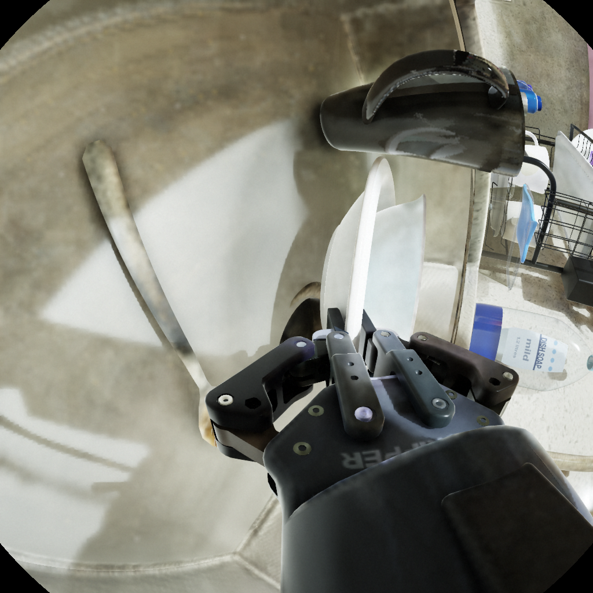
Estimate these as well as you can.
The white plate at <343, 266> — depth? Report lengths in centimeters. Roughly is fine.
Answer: 16 cm.
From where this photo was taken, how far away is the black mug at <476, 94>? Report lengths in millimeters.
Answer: 105 mm.
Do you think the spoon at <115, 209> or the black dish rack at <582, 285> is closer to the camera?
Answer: The spoon.
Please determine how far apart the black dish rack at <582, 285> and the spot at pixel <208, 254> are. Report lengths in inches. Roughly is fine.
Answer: 24 in.
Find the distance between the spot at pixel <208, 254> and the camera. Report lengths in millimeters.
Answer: 139 mm.
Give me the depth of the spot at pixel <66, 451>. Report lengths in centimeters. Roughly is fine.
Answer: 8 cm.
